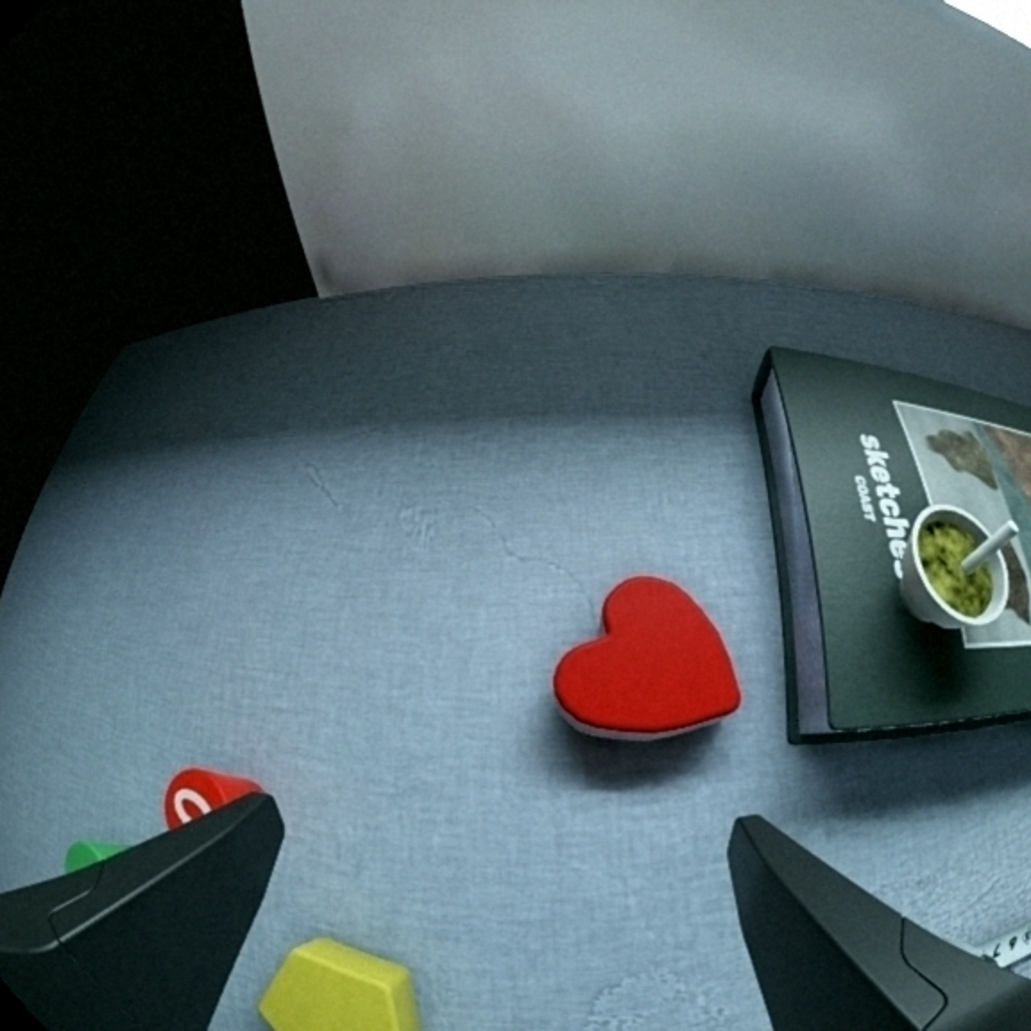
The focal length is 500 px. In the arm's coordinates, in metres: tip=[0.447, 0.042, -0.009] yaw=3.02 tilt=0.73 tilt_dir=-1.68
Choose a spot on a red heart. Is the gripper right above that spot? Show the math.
Red heart: at (650, 659)
Going straight down, the gripper lands at: (526, 825)
Offset right in the picture: about 0.037 m
Offset up in the picture: about 0.050 m
Picture right, in the arm's axes = (cos(yaw), sin(yaw)) = (cos(3.02), sin(3.02)) = (-0.993, 0.121)
Picture up, in the arm's axes = (-sin(yaw), cos(yaw)) = (-0.121, -0.993)
Move = offset right * picture right + offset up * picture up = 0.037 * (-0.993, 0.121) + 0.050 * (-0.121, -0.993) = (-0.043, -0.045) m
Target = tip + move = (0.447, 0.042) + (-0.043, -0.045) = (0.404, -0.003) m
Distance to move = sqrt((-0.043)^2 + (-0.045)^2) = 0.062 m
Lined up (within 0.02 m)? 0.062 >= 0.02, so no
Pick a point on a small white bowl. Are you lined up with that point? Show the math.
Small white bowl: at (965, 564)
Going straight down, the gripper lands at: (526, 825)
Offset right in the picture: about 0.135 m
Offset up in the picture: about 0.062 m
Picture right, in the arm's axes = (cos(yaw), sin(yaw)) = (cos(3.02), sin(3.02)) = (-0.993, 0.121)
Picture up, in the arm's axes = (-sin(yaw), cos(yaw)) = (-0.121, -0.993)
Move = offset right * picture right + offset up * picture up = 0.135 * (-0.993, 0.121) + 0.062 * (-0.121, -0.993) = (-0.142, -0.045) m
Target = tip + move = (0.447, 0.042) + (-0.142, -0.045) = (0.305, -0.003) m
Distance to move = sqrt((-0.142)^2 + (-0.045)^2) = 0.149 m
Lined up (within 0.02 m)? 0.149 >= 0.02, so no
